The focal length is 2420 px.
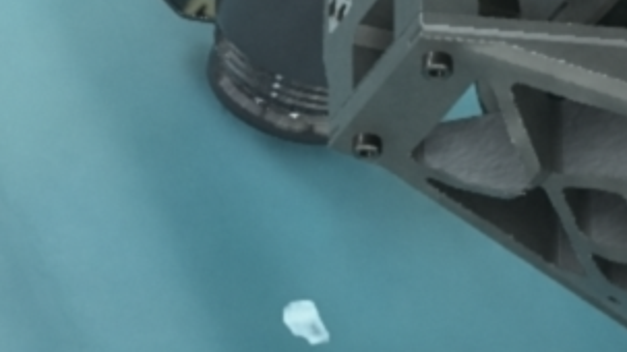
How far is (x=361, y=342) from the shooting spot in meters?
0.746

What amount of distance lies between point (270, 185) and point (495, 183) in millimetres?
396

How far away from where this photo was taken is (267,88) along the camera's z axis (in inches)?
31.79

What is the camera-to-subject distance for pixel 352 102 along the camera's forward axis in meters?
0.404

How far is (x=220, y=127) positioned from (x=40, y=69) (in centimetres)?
6.4

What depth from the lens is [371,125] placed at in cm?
40.4

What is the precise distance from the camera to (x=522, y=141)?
391 mm

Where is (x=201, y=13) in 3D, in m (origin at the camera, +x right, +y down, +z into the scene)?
(-0.038, -0.056, 0.833)

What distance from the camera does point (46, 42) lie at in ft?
2.716

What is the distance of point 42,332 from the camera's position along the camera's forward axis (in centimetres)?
71.4

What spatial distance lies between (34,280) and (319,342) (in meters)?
0.089

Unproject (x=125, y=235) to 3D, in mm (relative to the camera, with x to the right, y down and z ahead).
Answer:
(-59, 18, 758)

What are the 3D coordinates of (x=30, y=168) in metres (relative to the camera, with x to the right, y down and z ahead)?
(-0.091, -0.002, 0.772)

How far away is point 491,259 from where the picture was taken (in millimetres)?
795

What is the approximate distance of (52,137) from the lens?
0.788 metres
